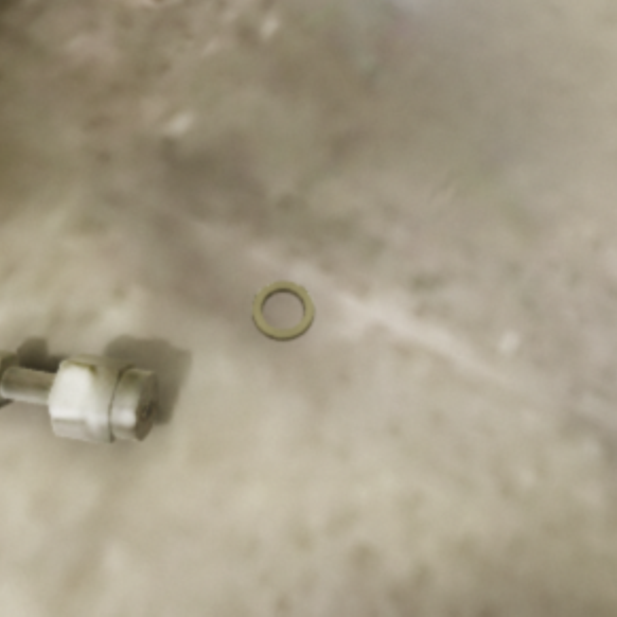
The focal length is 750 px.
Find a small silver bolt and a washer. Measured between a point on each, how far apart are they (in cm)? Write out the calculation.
Small silver bolt: at (83, 403), depth: about 18.1 cm
Washer: at (259, 302), depth: about 21.1 cm
Difference in the image plane: about 4.7 cm
Depth difference = 21.1 - 18.1 = 3.0 cm
Distance = sqrt(difference in the image plane^2 + depth difference^2) = sqrt(4.7^2 + 3.0^2) = 5.6 cm
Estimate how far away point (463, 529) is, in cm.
18.7
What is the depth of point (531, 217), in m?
0.227
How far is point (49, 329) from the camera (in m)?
0.210
